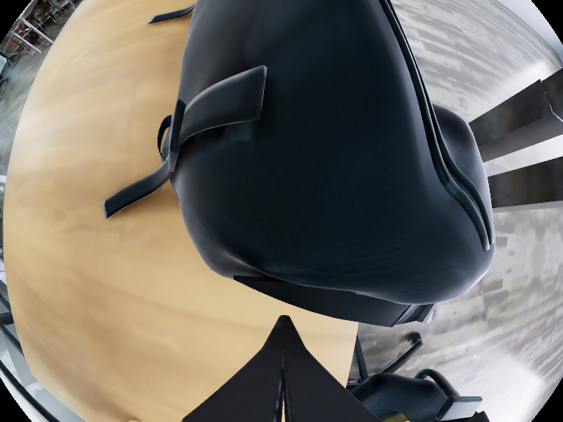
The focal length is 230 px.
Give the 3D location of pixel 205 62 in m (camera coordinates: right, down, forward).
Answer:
(-0.048, -0.093, 0.114)

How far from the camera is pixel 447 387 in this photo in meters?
0.390

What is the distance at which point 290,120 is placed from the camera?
0.220 ft

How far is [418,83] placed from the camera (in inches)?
2.19

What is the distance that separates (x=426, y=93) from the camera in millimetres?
59

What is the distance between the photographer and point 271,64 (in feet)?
0.242

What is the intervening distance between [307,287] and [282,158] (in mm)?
39

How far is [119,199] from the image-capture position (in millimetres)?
222

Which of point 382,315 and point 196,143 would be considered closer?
point 382,315

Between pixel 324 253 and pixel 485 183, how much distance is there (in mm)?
73

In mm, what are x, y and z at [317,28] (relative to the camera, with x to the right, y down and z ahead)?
(13, -64, 60)

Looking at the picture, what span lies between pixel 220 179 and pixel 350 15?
78 millimetres

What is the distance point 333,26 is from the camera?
0.057m

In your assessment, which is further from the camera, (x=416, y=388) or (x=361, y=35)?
(x=416, y=388)

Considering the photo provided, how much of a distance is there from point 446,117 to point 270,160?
9.0 cm

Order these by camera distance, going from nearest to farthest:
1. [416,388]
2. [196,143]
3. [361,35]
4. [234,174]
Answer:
1. [361,35]
2. [234,174]
3. [196,143]
4. [416,388]

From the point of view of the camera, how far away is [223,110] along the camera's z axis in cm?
7.5
